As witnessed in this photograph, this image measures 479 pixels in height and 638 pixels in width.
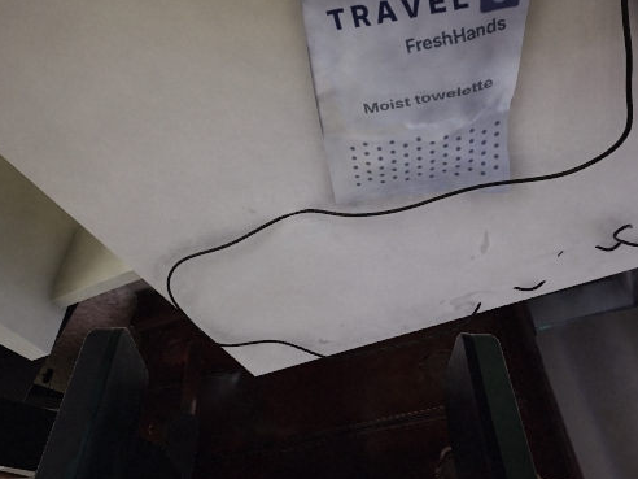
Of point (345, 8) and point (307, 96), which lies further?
point (307, 96)

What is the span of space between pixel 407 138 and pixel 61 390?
1781mm

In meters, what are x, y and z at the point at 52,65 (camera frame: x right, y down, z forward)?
(-0.076, -0.050, 0.147)

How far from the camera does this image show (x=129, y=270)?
1.039ft

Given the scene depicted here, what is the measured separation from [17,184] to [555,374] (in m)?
1.23

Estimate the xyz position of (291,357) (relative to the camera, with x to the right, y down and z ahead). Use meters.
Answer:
(-0.014, 0.060, 0.262)

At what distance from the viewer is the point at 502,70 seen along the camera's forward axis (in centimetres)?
15.0

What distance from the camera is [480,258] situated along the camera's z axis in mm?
213

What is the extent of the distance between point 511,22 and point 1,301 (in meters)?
0.31

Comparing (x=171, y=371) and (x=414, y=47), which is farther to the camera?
(x=171, y=371)

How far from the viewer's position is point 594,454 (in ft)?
3.59

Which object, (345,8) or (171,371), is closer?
(345,8)

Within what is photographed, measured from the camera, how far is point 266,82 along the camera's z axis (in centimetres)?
15.3

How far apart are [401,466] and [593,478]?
54.9cm

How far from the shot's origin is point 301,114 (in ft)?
0.53

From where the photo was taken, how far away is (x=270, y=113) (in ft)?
0.53

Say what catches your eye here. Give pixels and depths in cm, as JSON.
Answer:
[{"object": "small wipe sachet", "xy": [380, 52], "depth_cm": 14.2}]

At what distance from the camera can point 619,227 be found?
20.2 cm
